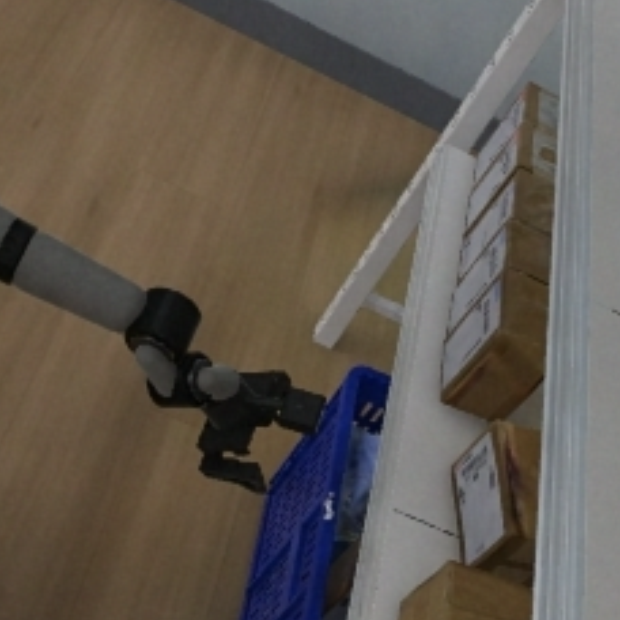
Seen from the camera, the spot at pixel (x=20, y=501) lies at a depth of 1.48 m.
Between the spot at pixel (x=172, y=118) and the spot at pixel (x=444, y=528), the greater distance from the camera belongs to the spot at pixel (x=172, y=118).
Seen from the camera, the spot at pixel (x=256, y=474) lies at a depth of 1.11 m.
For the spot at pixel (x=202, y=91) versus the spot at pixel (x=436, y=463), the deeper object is the spot at pixel (x=202, y=91).
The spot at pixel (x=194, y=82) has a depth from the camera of 2.29 m.
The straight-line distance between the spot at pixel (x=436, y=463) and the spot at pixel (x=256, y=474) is 0.21 m.
